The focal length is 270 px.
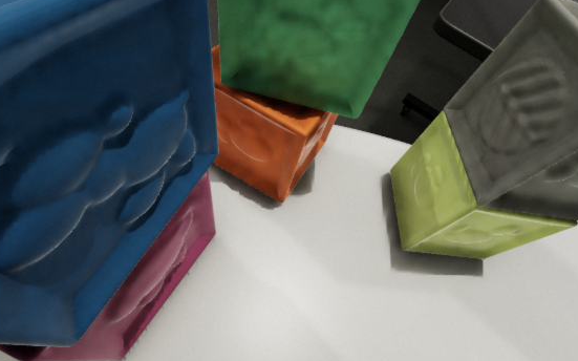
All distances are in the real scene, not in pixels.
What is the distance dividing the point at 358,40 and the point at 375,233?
97 millimetres

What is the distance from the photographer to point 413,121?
1.345 meters

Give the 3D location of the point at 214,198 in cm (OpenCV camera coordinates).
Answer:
(-3.5, 0.9, 13.9)

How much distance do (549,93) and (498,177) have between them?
0.031 meters

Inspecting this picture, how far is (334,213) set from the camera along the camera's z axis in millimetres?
145

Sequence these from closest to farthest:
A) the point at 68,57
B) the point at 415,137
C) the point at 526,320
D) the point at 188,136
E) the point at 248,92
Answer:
the point at 68,57 < the point at 188,136 < the point at 248,92 < the point at 526,320 < the point at 415,137

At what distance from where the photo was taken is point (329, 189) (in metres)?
0.153

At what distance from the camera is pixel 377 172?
166 mm

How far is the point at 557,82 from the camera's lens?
73mm

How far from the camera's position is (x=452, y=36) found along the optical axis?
0.272 m

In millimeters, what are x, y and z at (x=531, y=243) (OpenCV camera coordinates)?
(158, 41, 156)

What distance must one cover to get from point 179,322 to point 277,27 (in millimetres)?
111

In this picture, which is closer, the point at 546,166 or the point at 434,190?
the point at 546,166

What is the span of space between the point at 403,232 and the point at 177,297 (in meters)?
0.111

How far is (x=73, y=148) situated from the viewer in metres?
0.040

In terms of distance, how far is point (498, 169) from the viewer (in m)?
0.091

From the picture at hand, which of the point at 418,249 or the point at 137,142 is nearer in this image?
the point at 137,142
